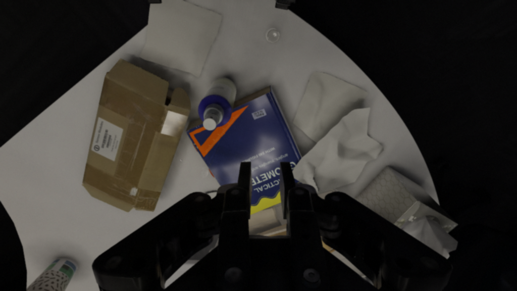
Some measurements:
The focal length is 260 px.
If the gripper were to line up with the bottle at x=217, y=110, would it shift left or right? Left, no doubt.
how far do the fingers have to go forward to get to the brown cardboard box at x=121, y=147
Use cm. Approximately 29.9 cm.
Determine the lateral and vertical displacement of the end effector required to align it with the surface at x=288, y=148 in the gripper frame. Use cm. It's 5.5 cm right and 12.1 cm down in the gripper's frame.
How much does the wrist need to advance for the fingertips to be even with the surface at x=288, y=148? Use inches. Looks like 12.7 in.
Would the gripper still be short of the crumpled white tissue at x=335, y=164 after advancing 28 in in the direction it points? no
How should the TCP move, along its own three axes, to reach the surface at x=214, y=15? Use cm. Measured from the fingertips in the gripper's frame, the surface at x=214, y=15 lies 8.2 cm left, 12.4 cm up and 34.9 cm forward.
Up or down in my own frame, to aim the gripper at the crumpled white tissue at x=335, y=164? Move down.
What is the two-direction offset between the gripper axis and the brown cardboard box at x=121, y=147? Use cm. Move 26.8 cm left and 10.7 cm down.
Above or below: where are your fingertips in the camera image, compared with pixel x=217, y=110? The fingertips appear below pixel x=217, y=110 in the camera image.
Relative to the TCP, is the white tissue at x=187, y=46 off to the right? no
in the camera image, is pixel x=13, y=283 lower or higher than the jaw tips In the camera image, pixel x=13, y=283 appears lower than the jaw tips.
